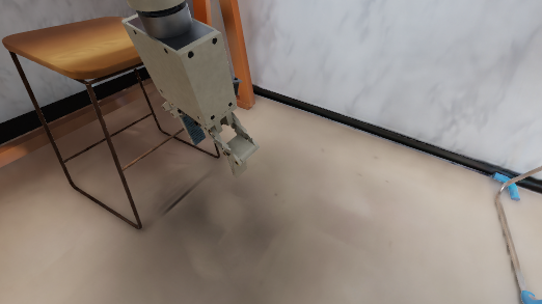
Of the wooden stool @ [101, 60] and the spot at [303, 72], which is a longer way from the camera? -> I'd go with the spot at [303, 72].
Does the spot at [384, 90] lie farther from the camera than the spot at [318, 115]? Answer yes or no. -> no
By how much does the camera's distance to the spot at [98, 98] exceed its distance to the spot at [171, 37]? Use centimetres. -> 96.1 centimeters behind.
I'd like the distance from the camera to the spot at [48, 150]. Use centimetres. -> 91.0 centimeters from the camera.
